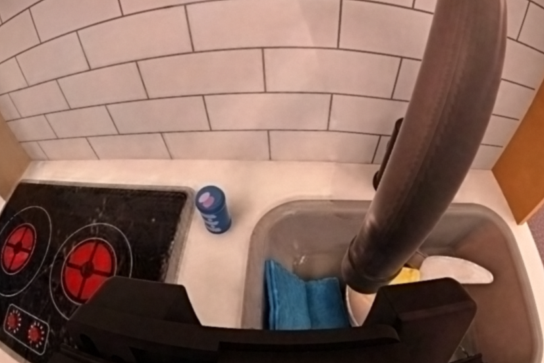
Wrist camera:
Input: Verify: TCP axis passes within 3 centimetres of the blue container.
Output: no
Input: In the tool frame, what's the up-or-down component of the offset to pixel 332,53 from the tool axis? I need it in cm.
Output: up by 16.2
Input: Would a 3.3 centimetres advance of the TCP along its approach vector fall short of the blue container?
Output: yes
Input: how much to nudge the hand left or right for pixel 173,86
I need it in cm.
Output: left by 8.6
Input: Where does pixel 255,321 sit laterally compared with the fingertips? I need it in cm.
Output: left by 1.7
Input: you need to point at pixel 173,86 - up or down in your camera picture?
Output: up
